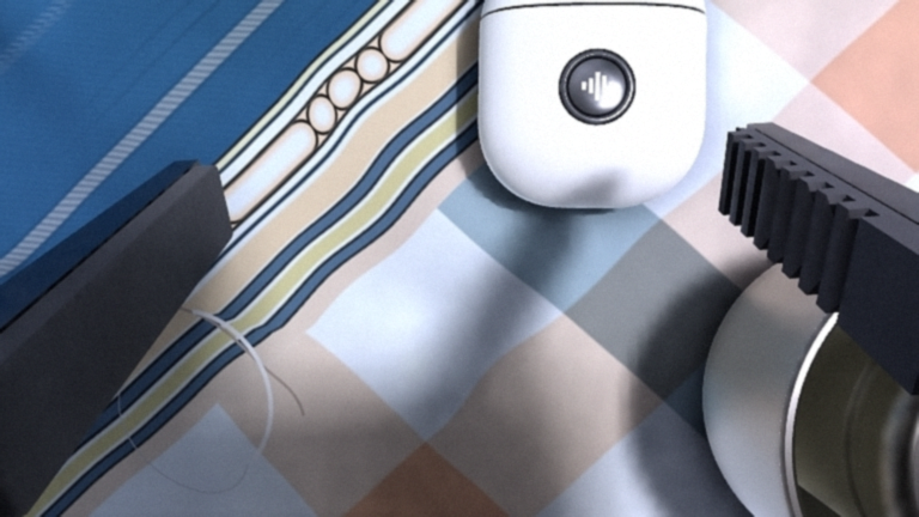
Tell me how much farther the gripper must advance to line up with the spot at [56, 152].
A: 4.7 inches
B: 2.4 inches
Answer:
B
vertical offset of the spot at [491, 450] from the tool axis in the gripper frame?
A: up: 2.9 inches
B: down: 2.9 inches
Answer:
B
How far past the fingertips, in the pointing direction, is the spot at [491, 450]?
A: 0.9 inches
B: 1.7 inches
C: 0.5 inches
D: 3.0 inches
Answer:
A
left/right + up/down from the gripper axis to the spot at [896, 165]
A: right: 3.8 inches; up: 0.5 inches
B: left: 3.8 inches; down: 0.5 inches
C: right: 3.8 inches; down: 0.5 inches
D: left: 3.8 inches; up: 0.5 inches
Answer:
C
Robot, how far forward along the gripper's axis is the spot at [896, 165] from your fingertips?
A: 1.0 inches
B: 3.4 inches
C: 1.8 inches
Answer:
C
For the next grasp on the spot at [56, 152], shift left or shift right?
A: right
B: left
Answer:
B
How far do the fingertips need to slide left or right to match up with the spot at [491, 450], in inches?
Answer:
right: 0.2 inches
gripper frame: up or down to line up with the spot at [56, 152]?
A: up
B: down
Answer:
B
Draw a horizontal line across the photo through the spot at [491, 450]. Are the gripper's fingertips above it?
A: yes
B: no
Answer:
A
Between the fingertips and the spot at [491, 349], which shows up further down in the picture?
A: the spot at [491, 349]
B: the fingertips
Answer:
A
